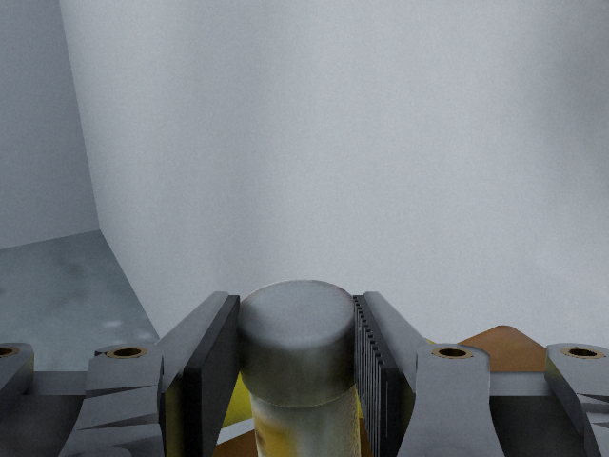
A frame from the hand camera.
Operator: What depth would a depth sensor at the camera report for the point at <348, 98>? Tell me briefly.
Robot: That's 508 mm.
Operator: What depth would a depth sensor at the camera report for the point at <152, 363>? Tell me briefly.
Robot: That's 87 mm.
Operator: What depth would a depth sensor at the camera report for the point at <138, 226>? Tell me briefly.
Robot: That's 1494 mm.
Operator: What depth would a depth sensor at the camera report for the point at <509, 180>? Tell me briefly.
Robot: That's 366 mm.
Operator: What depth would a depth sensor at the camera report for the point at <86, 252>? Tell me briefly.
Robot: That's 2015 mm.
